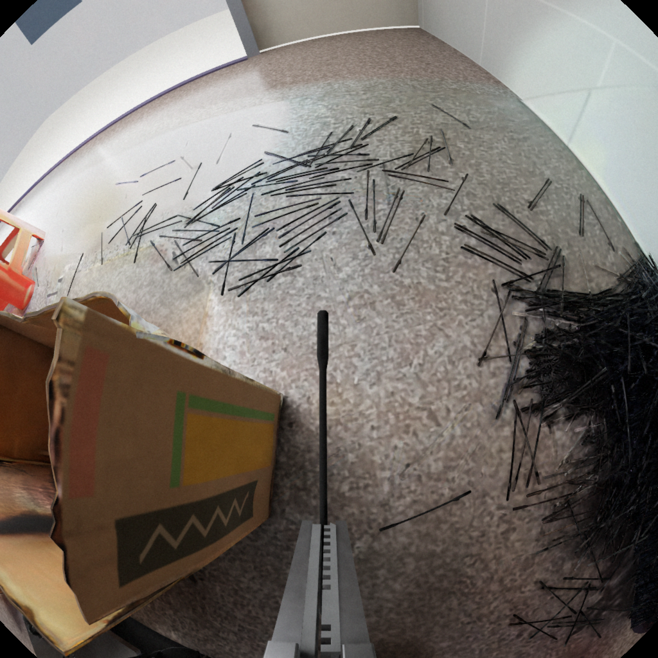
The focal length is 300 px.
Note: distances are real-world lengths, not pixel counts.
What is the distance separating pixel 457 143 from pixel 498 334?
0.39 metres

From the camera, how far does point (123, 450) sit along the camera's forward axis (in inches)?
4.69

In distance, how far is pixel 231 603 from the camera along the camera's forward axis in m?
0.28

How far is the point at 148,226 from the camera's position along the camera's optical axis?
1.762 feet

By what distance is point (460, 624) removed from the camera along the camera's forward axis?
23.1 cm

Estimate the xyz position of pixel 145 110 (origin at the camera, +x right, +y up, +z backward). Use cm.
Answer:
(-73.2, 87.3, -82.8)

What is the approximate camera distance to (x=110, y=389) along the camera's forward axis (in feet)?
0.38

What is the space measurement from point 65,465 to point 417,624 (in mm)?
423

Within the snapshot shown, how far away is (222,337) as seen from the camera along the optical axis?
0.42 meters

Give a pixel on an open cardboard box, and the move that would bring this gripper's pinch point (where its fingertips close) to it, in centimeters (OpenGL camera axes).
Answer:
(138,405), offset (-9.9, 3.1, -4.8)

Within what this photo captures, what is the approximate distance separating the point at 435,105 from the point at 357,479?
0.75 metres

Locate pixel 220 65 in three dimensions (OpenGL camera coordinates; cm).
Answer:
(-43.4, 105.8, -83.4)

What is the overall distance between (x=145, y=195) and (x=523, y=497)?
0.91 m

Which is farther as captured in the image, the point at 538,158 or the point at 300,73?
the point at 300,73

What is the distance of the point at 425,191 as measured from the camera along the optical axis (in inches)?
17.61

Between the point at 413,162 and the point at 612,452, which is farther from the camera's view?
the point at 413,162

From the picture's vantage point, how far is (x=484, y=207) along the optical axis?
1.381 feet

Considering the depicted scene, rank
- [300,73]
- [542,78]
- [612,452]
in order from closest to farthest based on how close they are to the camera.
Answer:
[612,452]
[542,78]
[300,73]
